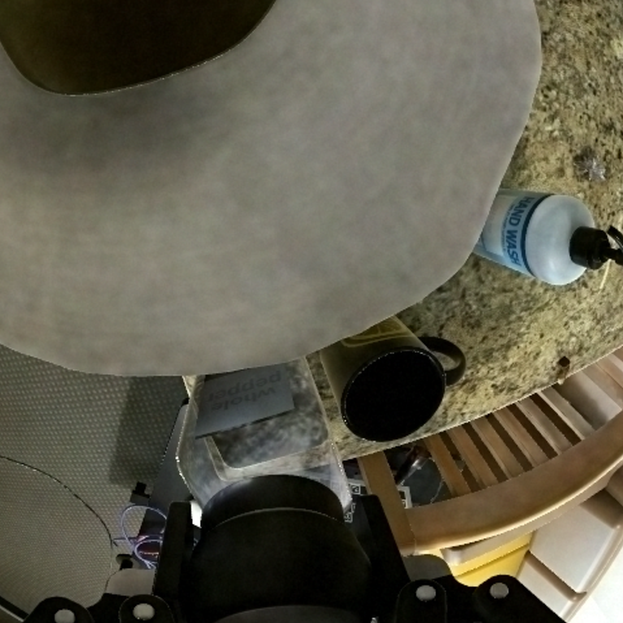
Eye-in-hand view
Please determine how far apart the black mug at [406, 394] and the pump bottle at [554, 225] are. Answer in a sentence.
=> The distance of the black mug at [406, 394] from the pump bottle at [554, 225] is about 18.4 centimeters.
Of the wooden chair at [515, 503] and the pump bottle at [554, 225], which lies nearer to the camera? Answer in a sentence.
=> Comparing the wooden chair at [515, 503] with the pump bottle at [554, 225], the nearer to the camera is the pump bottle.
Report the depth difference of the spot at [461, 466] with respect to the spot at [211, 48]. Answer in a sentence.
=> The spot at [461, 466] is farther from the camera than the spot at [211, 48] by 63.5 centimeters.
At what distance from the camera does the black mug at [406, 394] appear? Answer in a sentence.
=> The distance from the camera to the black mug at [406, 394] is 34.1 centimeters.
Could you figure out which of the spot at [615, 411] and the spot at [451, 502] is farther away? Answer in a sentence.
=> In terms of distance to the camera, between the spot at [615, 411] and the spot at [451, 502] the larger belongs to the spot at [615, 411].
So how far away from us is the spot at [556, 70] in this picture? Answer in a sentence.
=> The spot at [556, 70] has a depth from the camera of 32.1 centimeters.
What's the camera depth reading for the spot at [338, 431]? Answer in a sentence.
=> Measured from the camera, the spot at [338, 431] is 41.3 centimeters away.
